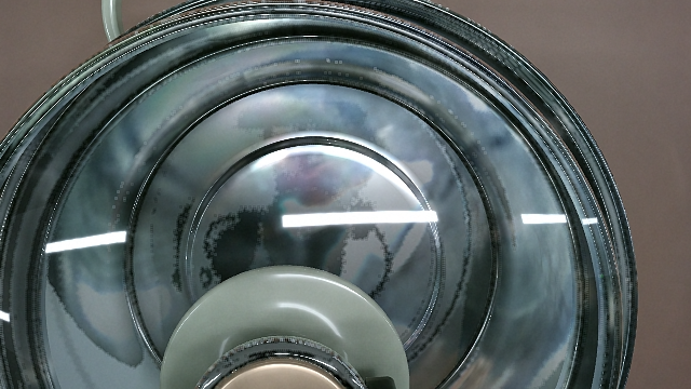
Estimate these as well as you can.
How far does the point at (219,313) lie from the point of view of this shot? Reply in plain English.
Answer:
Around 16.0 centimeters.
distance camera the point at (640,273)
Reply in plain English.
Answer:
36.3 centimeters.
Give an estimate of the distance between the point at (654,135) and the point at (568,51). Reply in plain English.
Answer:
7.4 centimeters
please estimate depth for the point at (654,135)
Reply in plain English.
Answer:
I'd say 35.3 centimeters.
Determine the distance from the point at (640,273) to the point at (219,313). Reply in plain English.
Answer:
About 29.8 centimeters, straight-line.
Could you estimate how far the point at (672,166) is from the camera? Reply in plain English.
Answer:
35.6 centimeters.
distance camera the point at (568,51)
Reply in plain English.
Answer:
Approximately 34.5 centimeters.
